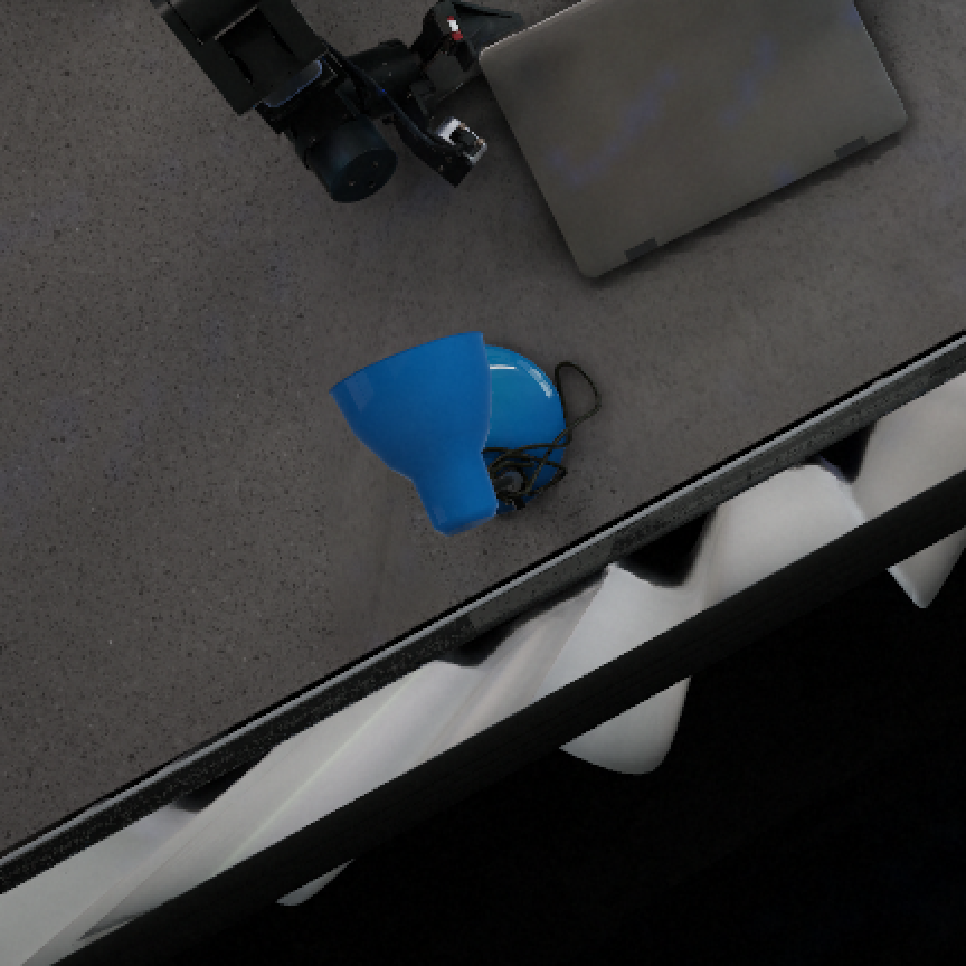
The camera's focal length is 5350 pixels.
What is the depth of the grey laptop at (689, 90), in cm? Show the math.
Real span ≈ 30.3 cm
Opposite edges: (530, 167), (856, 10)
Span in the image = √((856 - 530)² + (167 - 10)²) = 362 px
Distance from the camera = focal length · real span / span in the image = 5350 · 30.3 / 362 = 447.8 cm
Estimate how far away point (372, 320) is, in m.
4.51
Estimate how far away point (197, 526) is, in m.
4.51
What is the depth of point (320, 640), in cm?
451.5
